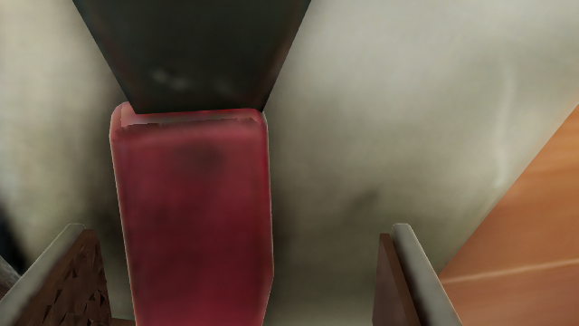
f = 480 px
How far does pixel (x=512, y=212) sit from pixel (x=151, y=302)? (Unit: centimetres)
Close to 11.2cm.
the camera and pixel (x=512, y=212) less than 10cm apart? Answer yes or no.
No.
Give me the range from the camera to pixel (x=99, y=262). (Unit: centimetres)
That's 10.4cm.
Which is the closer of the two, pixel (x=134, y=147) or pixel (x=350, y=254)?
Should be pixel (x=134, y=147).
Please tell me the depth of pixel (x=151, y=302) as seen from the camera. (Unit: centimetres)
11.6cm or so.
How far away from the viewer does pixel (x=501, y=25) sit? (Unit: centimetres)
It's roughly 10.4cm from the lens.
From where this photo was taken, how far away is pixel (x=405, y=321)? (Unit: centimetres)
It's about 8.0cm away.
